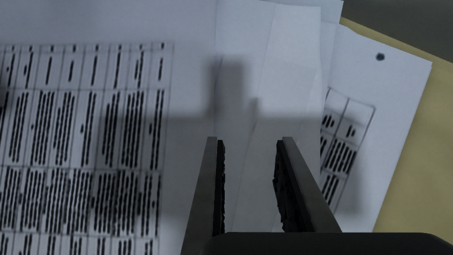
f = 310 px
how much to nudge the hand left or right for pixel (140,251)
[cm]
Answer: left: 6.5
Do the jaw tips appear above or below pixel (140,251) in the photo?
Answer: above
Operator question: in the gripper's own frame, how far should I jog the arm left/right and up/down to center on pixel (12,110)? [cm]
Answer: left: 16.3 and down: 1.7
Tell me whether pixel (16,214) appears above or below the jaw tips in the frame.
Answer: below
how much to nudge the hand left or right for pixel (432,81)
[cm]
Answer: right: 13.9
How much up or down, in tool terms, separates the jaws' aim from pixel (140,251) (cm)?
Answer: down: 9.0
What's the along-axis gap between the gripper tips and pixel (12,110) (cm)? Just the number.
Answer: 9.8
